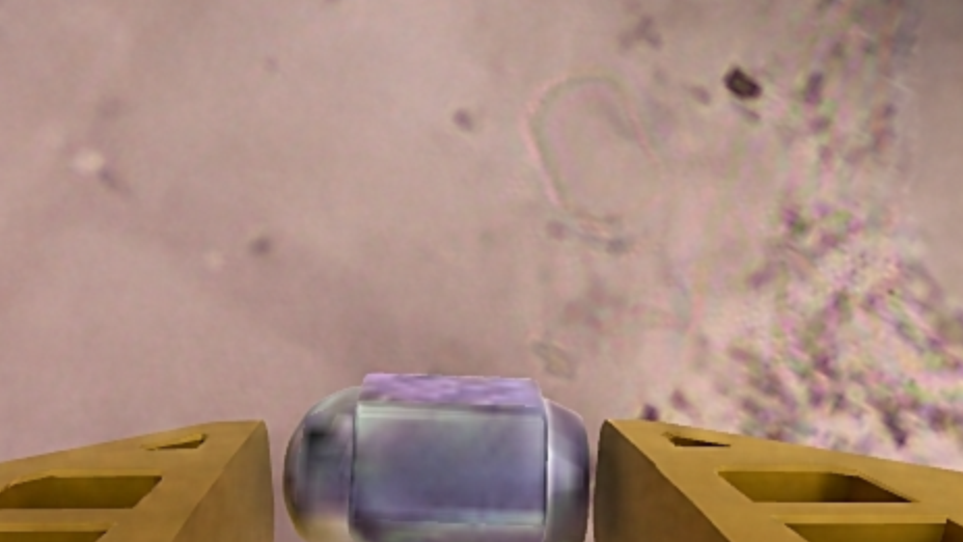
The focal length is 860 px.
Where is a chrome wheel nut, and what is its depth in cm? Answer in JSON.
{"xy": [393, 493], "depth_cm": 7.9}
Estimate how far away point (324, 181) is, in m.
0.171
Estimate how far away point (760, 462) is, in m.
0.068
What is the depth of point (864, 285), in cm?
16.4
